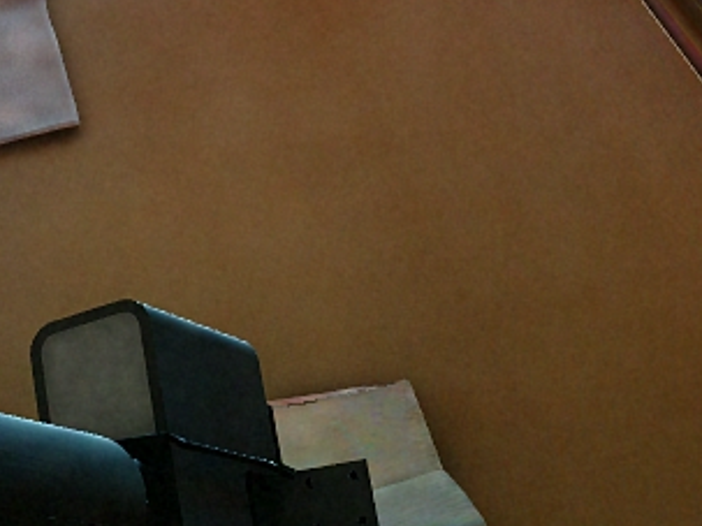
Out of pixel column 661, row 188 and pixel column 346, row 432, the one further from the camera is pixel column 661, row 188.
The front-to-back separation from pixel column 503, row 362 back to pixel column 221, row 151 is 0.133 meters.
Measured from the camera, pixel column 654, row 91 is 1.006 meters away.
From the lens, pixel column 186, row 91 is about 1.021 meters away.
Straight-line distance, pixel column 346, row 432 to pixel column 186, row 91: 0.306 meters.
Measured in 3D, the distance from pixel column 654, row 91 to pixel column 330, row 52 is 0.189 meters.
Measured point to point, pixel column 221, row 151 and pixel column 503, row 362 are 0.224 meters apart.
